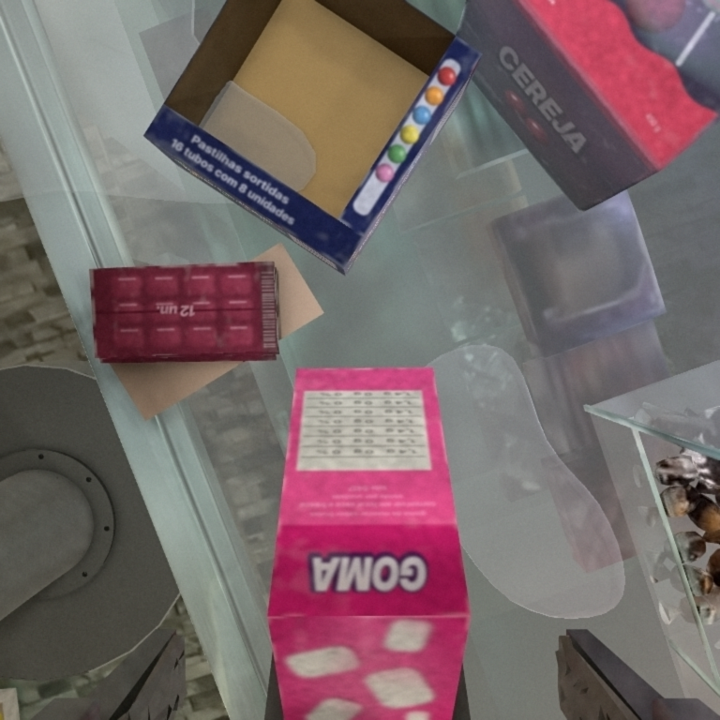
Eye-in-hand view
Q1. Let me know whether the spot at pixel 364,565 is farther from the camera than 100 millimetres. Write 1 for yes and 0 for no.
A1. 1

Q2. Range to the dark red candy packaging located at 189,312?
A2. 352 millimetres

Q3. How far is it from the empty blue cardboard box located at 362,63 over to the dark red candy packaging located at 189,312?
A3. 173 millimetres

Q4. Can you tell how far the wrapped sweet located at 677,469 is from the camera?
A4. 362 millimetres

